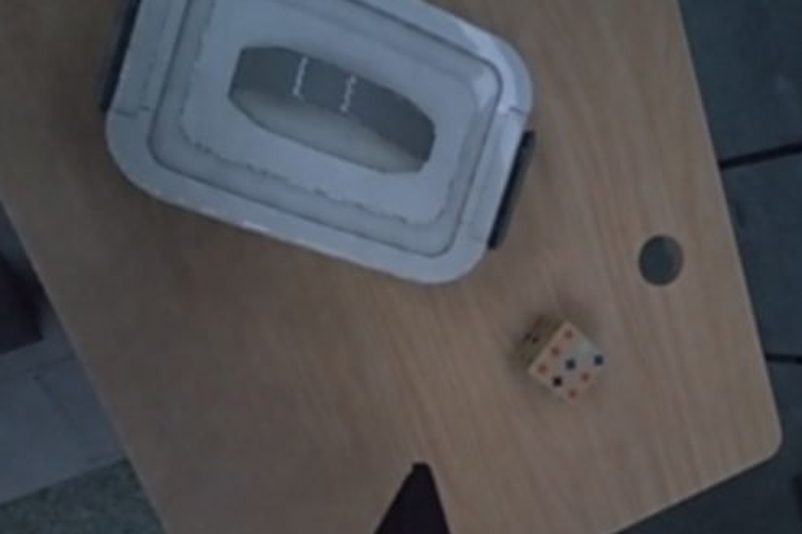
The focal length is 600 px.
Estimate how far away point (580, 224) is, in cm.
56.5
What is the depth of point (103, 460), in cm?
82.4
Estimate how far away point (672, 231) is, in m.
0.59
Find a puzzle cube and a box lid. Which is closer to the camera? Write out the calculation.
Puzzle cube: pixel (560, 364), depth ≈ 51.7 cm
Box lid: pixel (340, 70), depth ≈ 33.9 cm
Depths: 33.9 < 51.7
Closer: box lid
